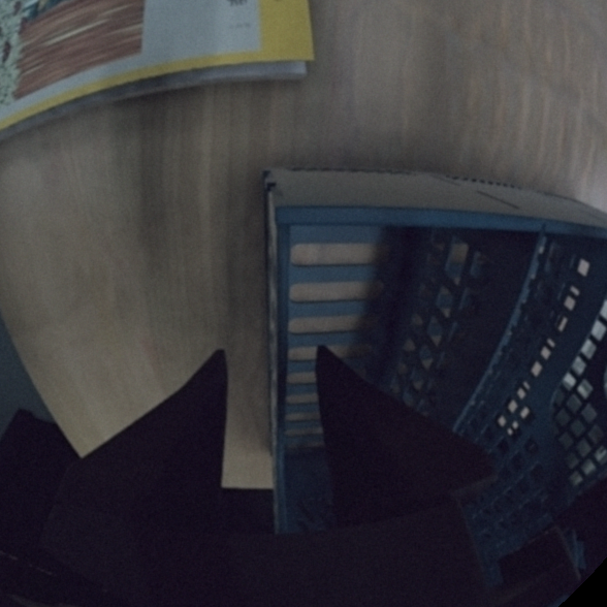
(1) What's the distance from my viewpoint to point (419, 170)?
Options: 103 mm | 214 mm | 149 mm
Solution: 149 mm
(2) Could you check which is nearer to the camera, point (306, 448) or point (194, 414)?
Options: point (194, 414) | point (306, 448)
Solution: point (194, 414)
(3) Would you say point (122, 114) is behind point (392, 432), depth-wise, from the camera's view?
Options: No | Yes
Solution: Yes
